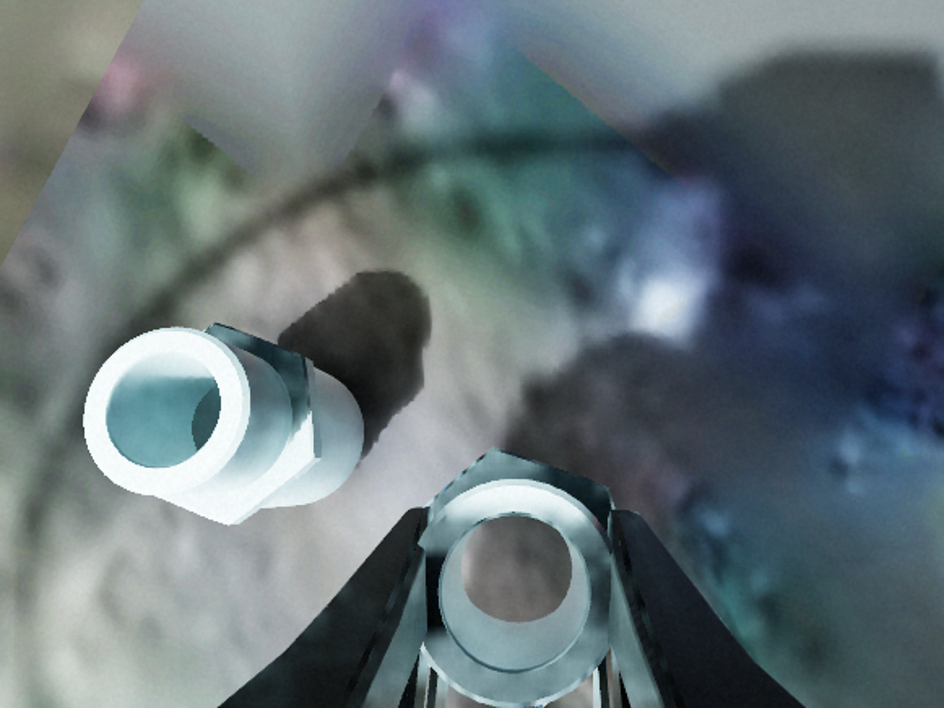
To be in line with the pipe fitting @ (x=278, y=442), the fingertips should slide 4.1 centimeters left.
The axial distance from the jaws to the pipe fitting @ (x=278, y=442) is 2.6 centimeters.
